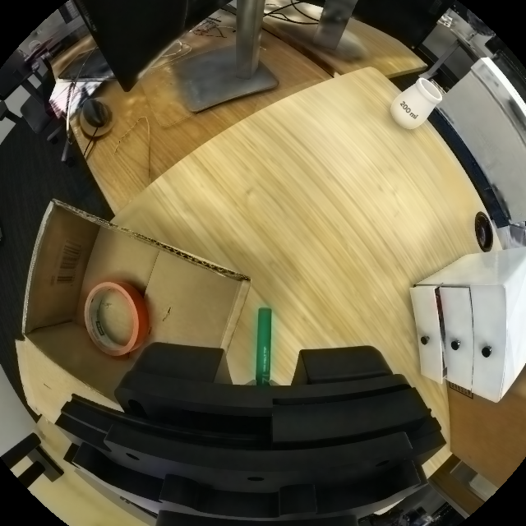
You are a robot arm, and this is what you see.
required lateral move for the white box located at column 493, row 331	right
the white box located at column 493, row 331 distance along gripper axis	0.6 inches
